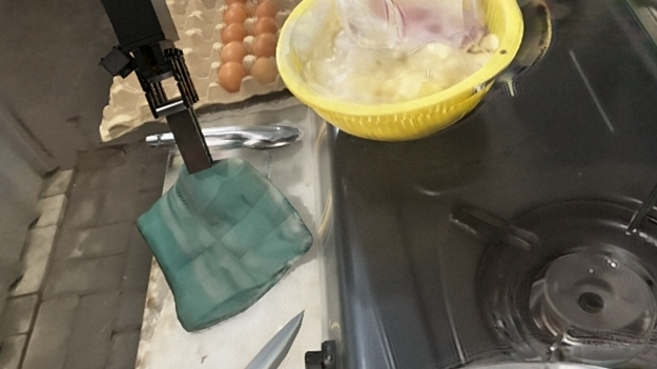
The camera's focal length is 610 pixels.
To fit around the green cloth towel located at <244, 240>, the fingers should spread 161mm.
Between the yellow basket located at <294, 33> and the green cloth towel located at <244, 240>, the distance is 221mm.
